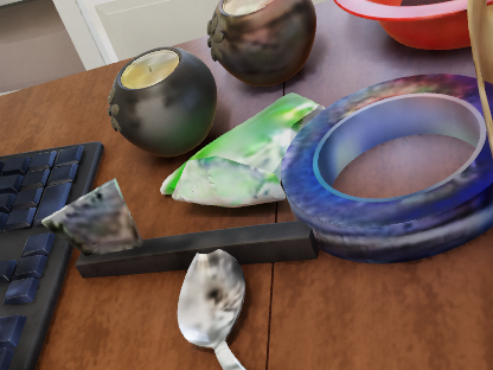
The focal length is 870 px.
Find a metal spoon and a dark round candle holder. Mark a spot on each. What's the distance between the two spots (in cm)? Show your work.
Metal spoon: at (222, 293), depth ~ 42.4 cm
Dark round candle holder: at (292, 24), depth ~ 50.6 cm
Difference in the image plane ~ 16.5 cm
Depth difference = 50.6 - 42.4 = 8.2 cm
Distance = sqrt(difference in the image plane**2 + depth difference**2) = sqrt(16.5**2 + 8.2**2) = 18.4 cm
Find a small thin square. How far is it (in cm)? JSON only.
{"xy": [98, 216], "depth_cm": 45.1}
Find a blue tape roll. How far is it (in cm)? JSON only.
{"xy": [386, 237], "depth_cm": 38.7}
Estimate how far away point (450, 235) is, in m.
0.38
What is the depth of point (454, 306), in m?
0.37
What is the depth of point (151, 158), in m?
0.54
